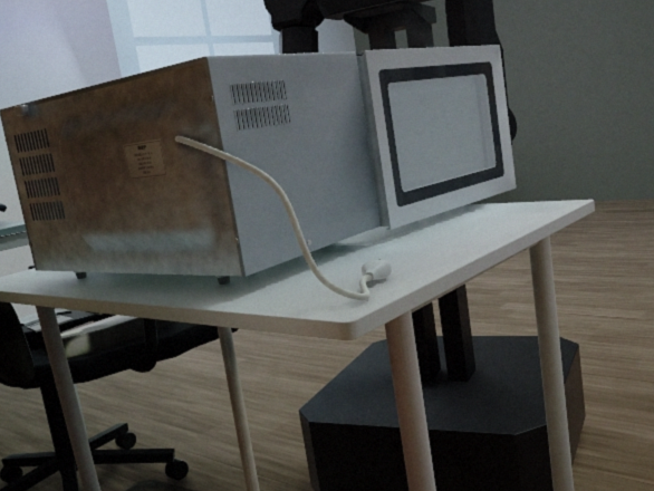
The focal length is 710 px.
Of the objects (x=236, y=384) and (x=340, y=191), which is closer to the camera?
(x=340, y=191)

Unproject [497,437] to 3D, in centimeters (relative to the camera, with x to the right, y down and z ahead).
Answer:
(35.3, 40.0, 146.2)

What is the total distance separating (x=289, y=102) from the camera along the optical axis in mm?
839

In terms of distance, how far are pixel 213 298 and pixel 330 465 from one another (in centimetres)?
99.5

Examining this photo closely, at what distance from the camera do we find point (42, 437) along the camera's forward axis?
246.7 cm

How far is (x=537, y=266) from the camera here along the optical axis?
3.254ft

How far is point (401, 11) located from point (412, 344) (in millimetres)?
1106

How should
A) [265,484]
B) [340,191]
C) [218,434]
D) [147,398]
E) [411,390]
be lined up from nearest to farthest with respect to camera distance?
[411,390]
[340,191]
[265,484]
[218,434]
[147,398]

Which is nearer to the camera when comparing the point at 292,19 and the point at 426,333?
the point at 292,19

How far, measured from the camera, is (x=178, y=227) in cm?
80.7

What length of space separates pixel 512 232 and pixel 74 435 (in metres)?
0.838

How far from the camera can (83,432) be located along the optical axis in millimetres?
1252

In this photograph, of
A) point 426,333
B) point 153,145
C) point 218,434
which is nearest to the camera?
point 153,145

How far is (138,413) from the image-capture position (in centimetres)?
255.3

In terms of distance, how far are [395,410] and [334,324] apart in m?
1.082

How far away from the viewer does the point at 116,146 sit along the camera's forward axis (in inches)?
33.19

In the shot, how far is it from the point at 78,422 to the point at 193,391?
1468mm

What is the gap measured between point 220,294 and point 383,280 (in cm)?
19.1

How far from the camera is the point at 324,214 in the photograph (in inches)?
34.95

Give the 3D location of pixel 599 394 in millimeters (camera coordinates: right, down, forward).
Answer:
(827, 451, 2128)

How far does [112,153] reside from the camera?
0.852 meters

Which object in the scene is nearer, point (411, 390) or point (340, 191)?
point (411, 390)

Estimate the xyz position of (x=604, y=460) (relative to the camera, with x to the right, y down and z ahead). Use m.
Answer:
(0.691, 0.535, 1.751)
